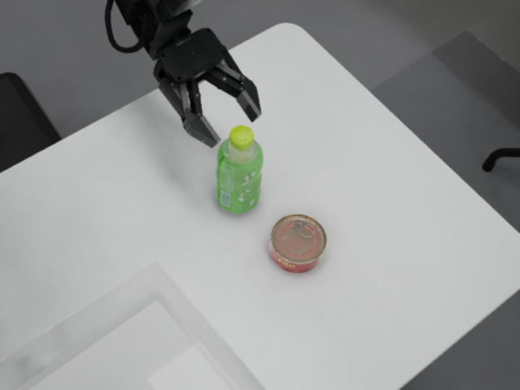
lens-to-red round can distance: 97.6cm
lens-to-green bottle located at (230, 185) distance: 96.3cm
the red round can est. width: 7.7cm
